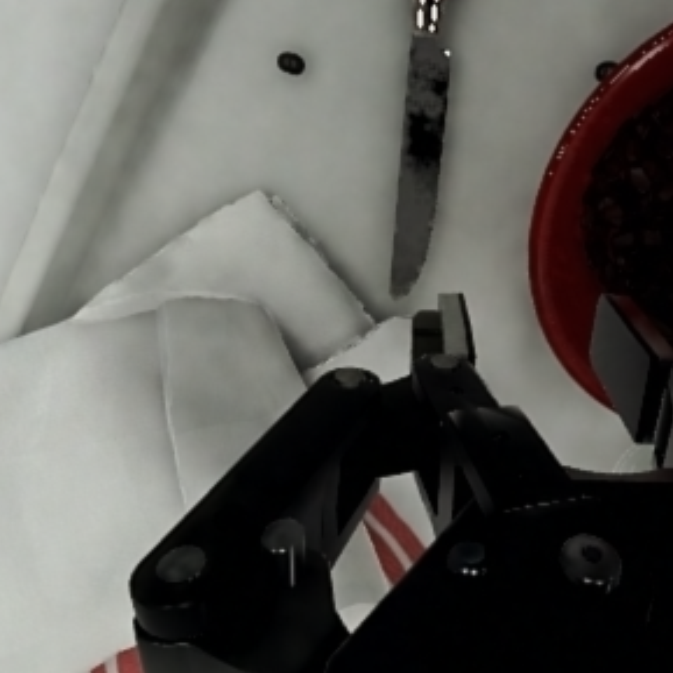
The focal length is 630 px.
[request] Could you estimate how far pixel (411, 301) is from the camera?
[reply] That's 286 millimeters.
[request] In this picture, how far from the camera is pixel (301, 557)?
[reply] Close to 86 millimeters.
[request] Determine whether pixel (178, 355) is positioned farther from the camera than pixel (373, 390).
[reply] yes
